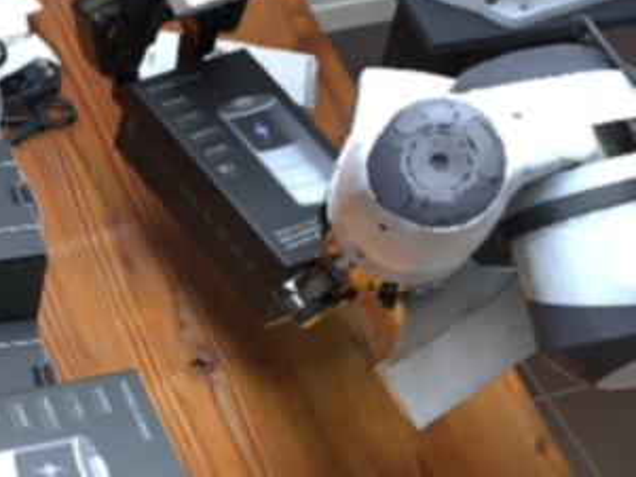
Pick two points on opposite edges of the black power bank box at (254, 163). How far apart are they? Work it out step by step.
True size ≈ 11.5 cm
Edge pixels: (181, 225), (309, 118)
Size in the image = √((309 − 181)² + (225 − 118)²) = 167 px
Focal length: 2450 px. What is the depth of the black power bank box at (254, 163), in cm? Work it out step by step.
Distance = focal length × true size / size in the image = 2450 × 11.5 / 167 = 168.7 cm
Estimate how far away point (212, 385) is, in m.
1.667
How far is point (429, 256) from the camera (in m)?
1.291
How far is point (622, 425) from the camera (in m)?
2.611
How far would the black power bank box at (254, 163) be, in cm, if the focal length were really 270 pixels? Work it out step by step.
Distance = focal length × true size / size in the image = 270 × 11.5 / 167 = 18.6 cm
